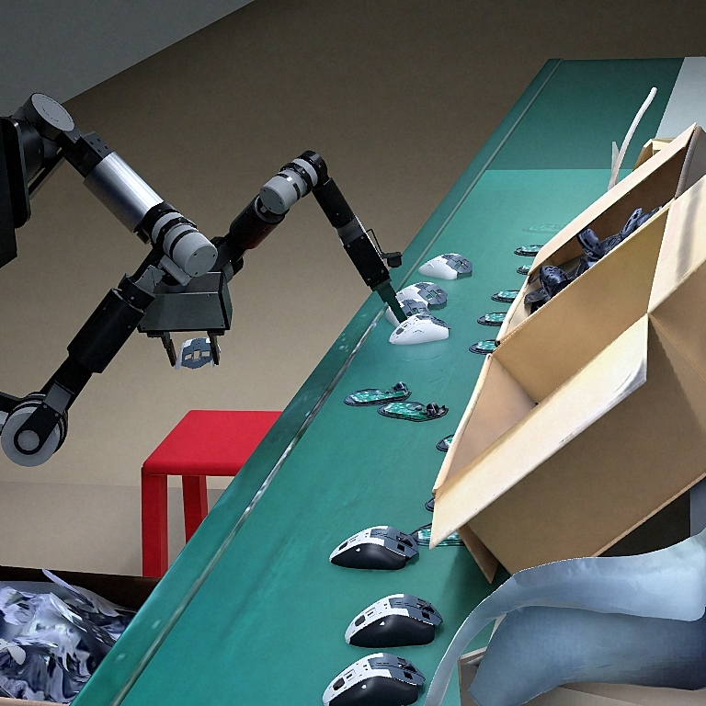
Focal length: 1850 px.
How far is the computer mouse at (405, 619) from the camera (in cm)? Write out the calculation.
Real size ≈ 11.1 cm
Endpoints: (350, 624), (441, 617)
Size in the image = √((441 − 350)² + (624 − 617)²) = 91 px
Distance = focal length × real size ÷ size in the image = 1850 × 11.1 ÷ 91 = 225.7 cm
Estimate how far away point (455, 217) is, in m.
4.114
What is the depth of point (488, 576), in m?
2.336
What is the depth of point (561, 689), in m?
1.586
